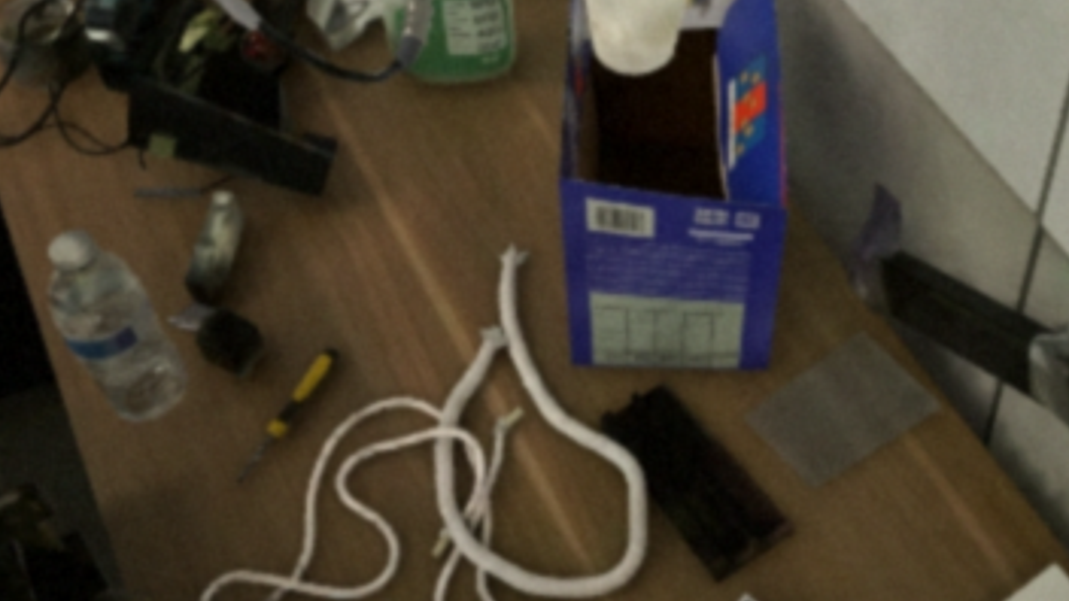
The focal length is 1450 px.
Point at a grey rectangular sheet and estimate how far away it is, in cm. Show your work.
Pixel: (806, 414)
Endpoints: (809, 367), (871, 452)
Size in the image = sqrt((871 - 809)^2 + (452 - 367)^2) = 105 px
Actual size ≈ 8.8 cm
Depth = focal length * actual size / size in the image = 1450 * 8.8 / 105 = 121.5 cm
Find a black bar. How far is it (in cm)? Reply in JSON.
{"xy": [970, 329], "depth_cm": 108.2}
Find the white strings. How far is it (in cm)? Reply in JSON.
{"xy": [475, 502], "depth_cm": 108.4}
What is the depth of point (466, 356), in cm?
118.8
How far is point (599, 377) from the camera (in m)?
1.18
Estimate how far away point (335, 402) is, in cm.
115.9
